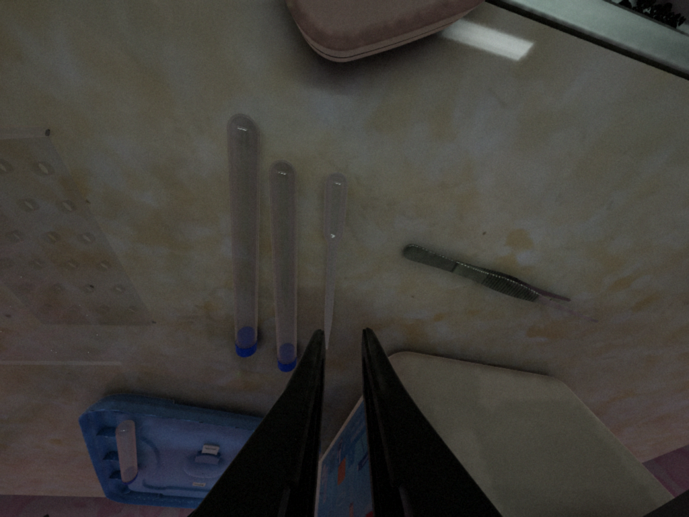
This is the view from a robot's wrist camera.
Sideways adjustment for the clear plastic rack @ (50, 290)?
19.0 centimetres left

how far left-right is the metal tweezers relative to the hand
11.4 centimetres right

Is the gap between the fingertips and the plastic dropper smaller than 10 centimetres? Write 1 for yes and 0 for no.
1

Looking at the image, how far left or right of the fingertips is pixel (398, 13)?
1.6 centimetres right

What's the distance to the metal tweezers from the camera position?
14.5 centimetres

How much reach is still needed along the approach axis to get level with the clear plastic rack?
4.7 centimetres

